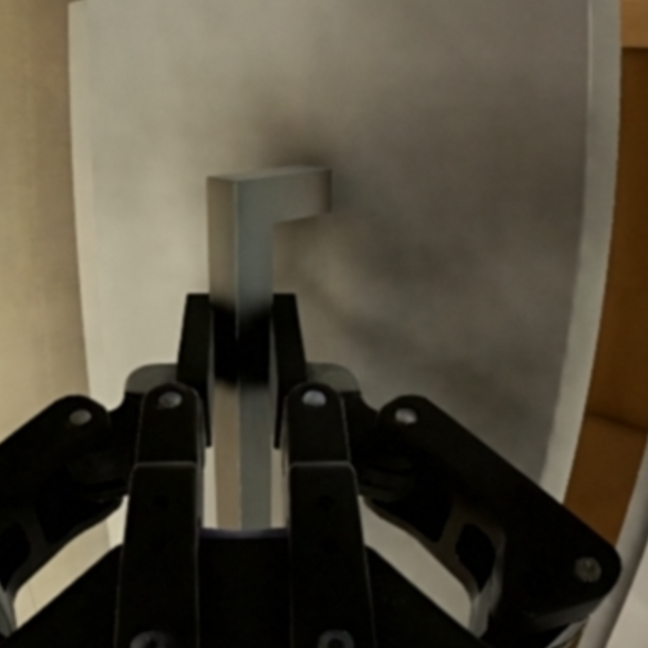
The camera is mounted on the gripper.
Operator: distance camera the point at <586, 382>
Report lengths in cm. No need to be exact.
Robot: 15 cm
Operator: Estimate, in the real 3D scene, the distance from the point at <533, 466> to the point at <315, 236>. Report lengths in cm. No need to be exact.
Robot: 8 cm
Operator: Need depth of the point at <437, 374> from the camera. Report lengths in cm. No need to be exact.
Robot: 16 cm
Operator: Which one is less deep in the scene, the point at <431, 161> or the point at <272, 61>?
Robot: The point at <431, 161>
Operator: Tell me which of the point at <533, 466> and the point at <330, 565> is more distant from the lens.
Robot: The point at <533, 466>
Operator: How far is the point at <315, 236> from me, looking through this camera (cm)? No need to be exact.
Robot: 18 cm
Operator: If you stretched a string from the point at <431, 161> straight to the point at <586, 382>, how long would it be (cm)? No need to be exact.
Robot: 6 cm
